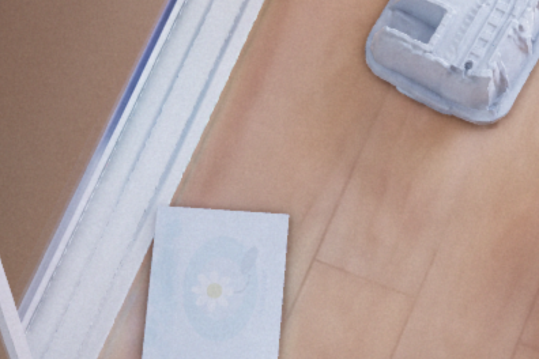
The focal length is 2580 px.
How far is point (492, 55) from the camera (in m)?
3.637
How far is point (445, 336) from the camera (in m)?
3.545
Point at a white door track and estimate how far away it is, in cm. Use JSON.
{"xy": [75, 309], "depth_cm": 353.9}
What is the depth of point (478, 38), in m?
3.653
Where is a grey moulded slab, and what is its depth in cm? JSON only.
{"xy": [434, 18], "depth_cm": 369.9}
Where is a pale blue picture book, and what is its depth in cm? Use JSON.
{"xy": [225, 271], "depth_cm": 356.2}
